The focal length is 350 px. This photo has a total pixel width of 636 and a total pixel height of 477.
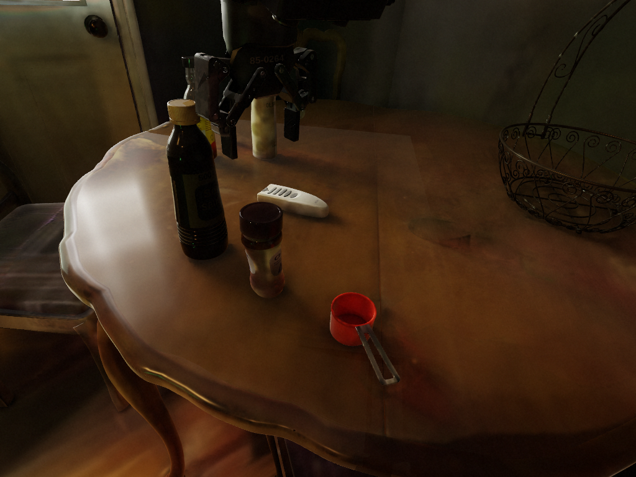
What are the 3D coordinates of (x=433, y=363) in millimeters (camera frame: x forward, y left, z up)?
(389, -127, -137)

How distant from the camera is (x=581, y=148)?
58.86 inches

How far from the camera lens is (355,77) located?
2003 mm

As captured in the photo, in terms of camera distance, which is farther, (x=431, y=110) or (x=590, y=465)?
(x=431, y=110)

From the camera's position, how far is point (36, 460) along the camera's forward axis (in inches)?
37.75

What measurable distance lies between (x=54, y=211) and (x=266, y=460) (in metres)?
0.954

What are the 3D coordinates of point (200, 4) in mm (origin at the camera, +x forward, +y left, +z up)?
(1382, 457, 915)

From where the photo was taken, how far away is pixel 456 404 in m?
0.351

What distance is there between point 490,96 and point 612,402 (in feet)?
5.606

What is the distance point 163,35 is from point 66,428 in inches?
54.34

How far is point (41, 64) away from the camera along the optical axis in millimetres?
1194

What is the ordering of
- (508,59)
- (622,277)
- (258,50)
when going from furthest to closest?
(508,59) → (622,277) → (258,50)

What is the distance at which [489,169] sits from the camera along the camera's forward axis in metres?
0.828

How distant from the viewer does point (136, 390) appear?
63.2 cm

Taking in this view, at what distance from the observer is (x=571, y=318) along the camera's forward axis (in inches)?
17.91

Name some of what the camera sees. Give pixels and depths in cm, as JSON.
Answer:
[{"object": "dark wire basket", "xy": [543, 134], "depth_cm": 76.9}, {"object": "small jar", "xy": [263, 264], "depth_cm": 41.6}, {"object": "red measuring cup", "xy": [351, 318], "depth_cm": 42.9}, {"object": "wooden chair", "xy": [303, 36], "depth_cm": 151.2}, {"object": "dark sauce bottle", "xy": [196, 148], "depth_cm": 41.8}, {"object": "white remote", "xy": [292, 201], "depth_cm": 61.0}]

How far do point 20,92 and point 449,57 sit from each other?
186.2 cm

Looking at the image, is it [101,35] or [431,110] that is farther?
[431,110]
